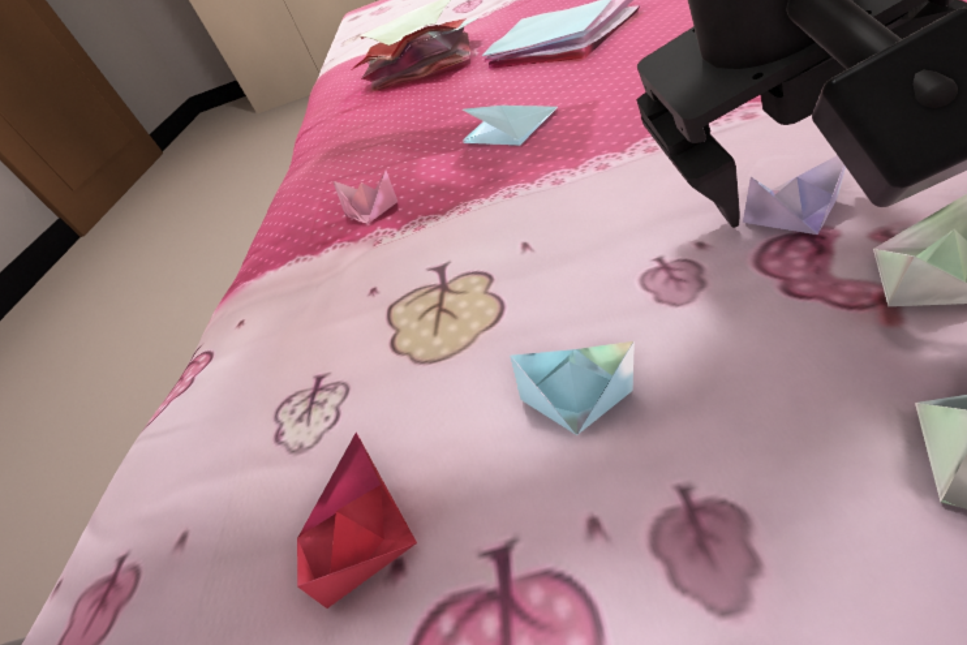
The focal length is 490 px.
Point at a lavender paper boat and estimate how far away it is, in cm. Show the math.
Pixel: (796, 198)
Endpoints: (749, 182), (837, 196)
Apparent size = sqrt((837 - 749)^2 + (196 - 182)^2) = 89 px
Real size ≈ 4.9 cm
Depth = focal length * real size / apparent size = 490 * 4.9 / 89 = 27.0 cm
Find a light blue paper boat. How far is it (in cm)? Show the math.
Pixel: (594, 385)
Endpoints: (520, 397), (633, 384)
Apparent size = sqrt((633 - 520)^2 + (397 - 384)^2) = 114 px
Real size ≈ 5.1 cm
Depth = focal length * real size / apparent size = 490 * 5.1 / 114 = 21.9 cm
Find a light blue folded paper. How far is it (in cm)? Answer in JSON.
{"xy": [515, 120], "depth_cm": 49.8}
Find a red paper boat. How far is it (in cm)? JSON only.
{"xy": [360, 507], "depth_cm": 20.1}
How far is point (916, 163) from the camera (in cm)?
14.2
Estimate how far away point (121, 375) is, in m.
1.289
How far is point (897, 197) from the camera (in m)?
0.152
